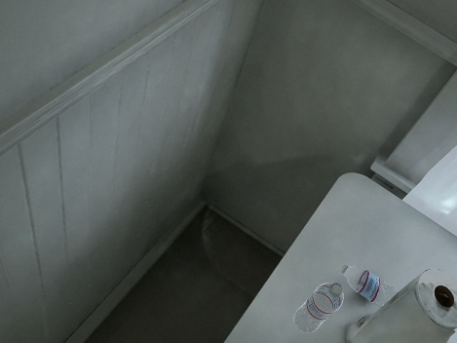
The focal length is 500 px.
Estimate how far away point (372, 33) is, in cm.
131.4
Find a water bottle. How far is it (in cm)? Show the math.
Pixel: (312, 317)
Edge pixels: (307, 298), (327, 318)
Size in pixels = sqrt((327 - 307)^2 + (318 - 298)^2) = 28 px
True size ≈ 6.2 cm
Depth = focal length * true size / size in pixels = 500 * 6.2 / 28 = 110.7 cm
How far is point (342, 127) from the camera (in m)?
1.564
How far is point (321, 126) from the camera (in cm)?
160.5
